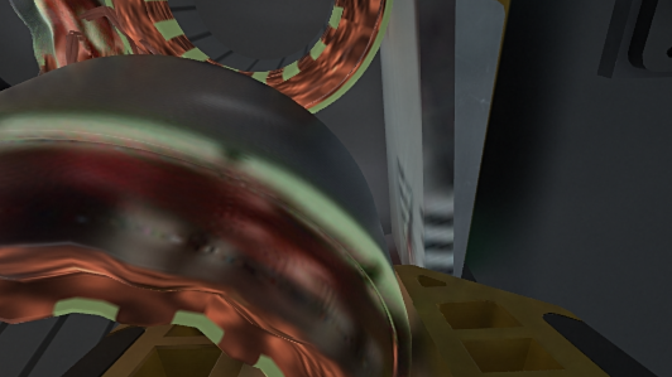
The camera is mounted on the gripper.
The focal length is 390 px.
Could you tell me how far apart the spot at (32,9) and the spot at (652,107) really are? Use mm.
1245 millimetres.

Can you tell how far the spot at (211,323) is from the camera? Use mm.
55 millimetres.

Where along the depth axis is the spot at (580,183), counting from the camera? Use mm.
1068 millimetres.

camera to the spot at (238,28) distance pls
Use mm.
195 millimetres.

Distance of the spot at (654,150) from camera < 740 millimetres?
No.

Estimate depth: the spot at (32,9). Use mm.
131 millimetres.

